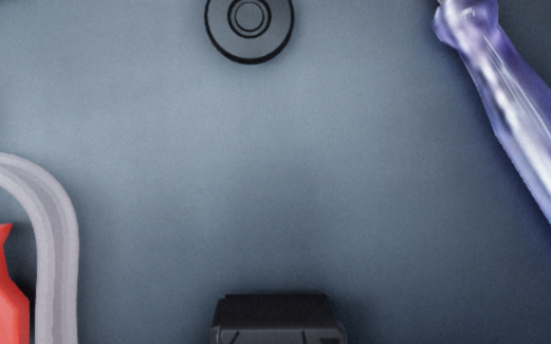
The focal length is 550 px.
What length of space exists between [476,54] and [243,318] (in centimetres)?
7.6

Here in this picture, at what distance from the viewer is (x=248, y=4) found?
12.4 cm

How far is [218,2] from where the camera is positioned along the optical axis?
4.86 inches

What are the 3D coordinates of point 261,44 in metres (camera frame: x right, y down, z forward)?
(-0.003, -0.029, 0.124)

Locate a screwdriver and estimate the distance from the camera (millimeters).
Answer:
(495, 62), 118 millimeters

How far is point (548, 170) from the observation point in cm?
11.9

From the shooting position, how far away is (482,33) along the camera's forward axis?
11.8 centimetres

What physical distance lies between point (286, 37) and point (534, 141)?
0.059 m

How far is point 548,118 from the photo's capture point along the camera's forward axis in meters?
0.117

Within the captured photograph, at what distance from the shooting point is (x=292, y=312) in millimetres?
118

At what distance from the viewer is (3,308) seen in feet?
0.387

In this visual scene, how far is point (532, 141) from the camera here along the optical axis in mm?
119

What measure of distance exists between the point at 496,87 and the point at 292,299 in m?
0.066

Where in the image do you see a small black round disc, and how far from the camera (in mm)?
(248, 16), 124 mm

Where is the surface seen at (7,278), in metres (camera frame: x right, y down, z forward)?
(-0.060, 0.024, 0.123)

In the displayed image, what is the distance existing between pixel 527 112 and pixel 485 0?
2.5 cm
